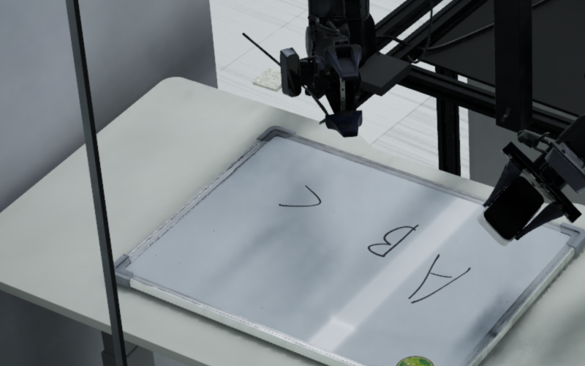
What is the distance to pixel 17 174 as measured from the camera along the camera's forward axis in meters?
3.22

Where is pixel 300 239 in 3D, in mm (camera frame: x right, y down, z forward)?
(12, 87, 3054)

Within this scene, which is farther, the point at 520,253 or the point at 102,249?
the point at 520,253

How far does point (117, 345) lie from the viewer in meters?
2.89

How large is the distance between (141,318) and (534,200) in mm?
609

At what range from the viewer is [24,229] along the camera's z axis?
3.15 meters

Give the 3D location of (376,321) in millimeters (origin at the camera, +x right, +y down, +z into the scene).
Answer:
(123, 202, 2884)

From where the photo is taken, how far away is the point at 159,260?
3.04 meters

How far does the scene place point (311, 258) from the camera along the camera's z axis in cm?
301.5

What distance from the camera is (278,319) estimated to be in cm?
290.4

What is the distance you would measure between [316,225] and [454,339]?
0.35 meters

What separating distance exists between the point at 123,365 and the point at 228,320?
0.17 m

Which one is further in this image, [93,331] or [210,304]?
[93,331]

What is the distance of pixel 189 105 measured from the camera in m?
3.40

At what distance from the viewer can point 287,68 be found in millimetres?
2955

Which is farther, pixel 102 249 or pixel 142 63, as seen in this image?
pixel 142 63

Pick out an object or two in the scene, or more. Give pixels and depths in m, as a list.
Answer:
- whiteboard (333, 271): 2.984 m

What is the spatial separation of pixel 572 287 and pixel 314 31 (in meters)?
0.56
